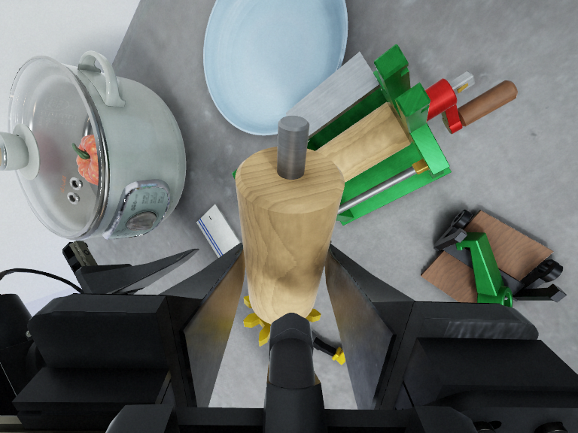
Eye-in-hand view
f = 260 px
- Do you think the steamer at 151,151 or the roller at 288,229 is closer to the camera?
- The roller.
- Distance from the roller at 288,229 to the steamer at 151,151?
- About 33.5 centimeters.
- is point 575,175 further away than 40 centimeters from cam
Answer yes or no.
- No.
